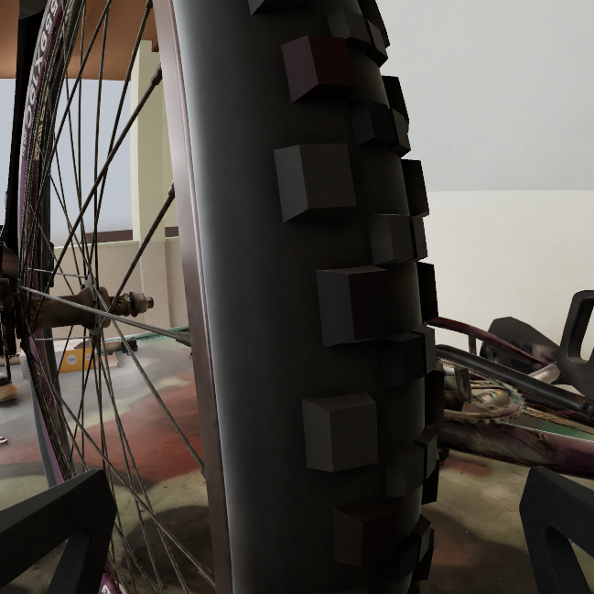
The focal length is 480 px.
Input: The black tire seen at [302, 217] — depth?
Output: about 7 cm
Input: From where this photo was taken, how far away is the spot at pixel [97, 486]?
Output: about 10 cm
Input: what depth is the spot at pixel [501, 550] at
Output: about 47 cm
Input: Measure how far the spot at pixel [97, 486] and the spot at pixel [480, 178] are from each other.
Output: about 113 cm
